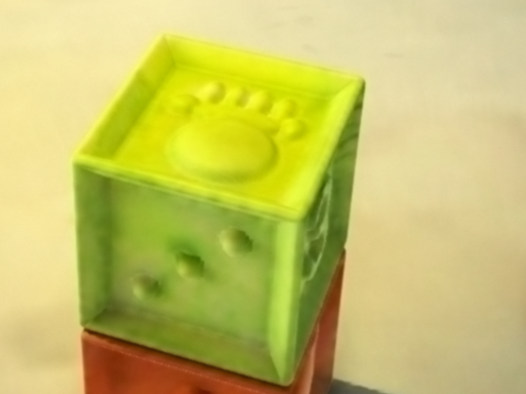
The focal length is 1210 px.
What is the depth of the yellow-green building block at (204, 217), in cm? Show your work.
Real size ≈ 7.5 cm
Opposite edges: (174, 354), (242, 50)
Size in pixels = √((242 − 174)² + (354 − 50)²) = 312 px
Depth = focal length × real size / size in pixels = 1210 × 7.5 / 312 = 29.1 cm
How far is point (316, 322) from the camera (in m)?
0.303
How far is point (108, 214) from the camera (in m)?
0.277
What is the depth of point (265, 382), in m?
0.286
